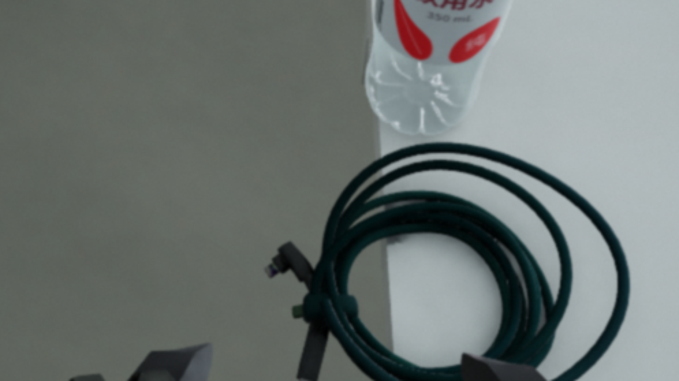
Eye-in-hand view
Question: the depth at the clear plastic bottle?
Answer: About 26.4 cm.

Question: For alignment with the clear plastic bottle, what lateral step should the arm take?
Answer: Maybe 4.5 cm right.

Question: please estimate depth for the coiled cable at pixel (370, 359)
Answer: 27.9 cm, roughly.

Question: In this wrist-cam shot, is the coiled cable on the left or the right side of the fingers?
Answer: Easy: right.

